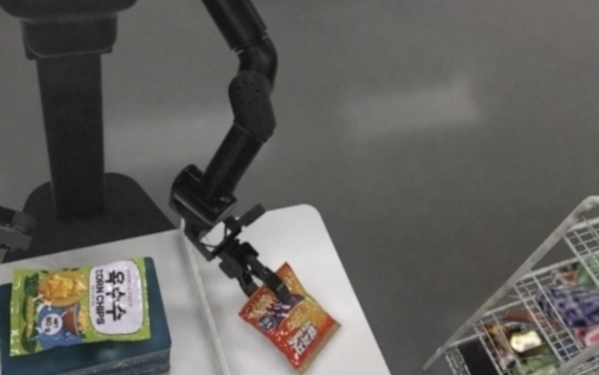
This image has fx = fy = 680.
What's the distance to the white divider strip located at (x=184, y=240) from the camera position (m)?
1.62
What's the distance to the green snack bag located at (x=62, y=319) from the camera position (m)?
1.23
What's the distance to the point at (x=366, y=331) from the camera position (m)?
1.59
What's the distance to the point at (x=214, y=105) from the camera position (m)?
2.93
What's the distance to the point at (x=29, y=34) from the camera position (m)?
1.29
